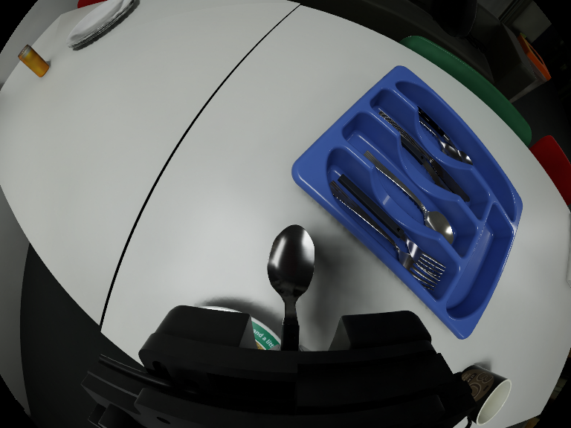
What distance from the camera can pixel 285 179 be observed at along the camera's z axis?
0.934ft

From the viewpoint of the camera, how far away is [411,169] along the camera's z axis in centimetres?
28.6

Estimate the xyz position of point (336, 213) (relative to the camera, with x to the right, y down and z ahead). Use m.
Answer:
(0.054, 0.000, 0.233)

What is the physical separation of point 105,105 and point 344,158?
1.428ft

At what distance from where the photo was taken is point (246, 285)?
26.1 centimetres

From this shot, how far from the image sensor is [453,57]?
33.1cm

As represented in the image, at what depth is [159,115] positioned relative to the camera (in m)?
0.29

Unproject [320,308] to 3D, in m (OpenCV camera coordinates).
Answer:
(0.044, 0.117, 0.260)

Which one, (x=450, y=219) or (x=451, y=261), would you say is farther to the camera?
(x=450, y=219)

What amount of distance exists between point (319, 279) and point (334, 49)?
39.1 cm

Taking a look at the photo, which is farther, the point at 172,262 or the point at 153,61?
the point at 153,61

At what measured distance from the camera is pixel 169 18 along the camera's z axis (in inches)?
13.53

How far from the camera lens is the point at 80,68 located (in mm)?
317

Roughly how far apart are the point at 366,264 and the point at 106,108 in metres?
0.51

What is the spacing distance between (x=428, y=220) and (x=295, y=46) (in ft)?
1.20

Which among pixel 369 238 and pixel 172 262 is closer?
pixel 369 238

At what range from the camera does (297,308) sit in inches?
10.19
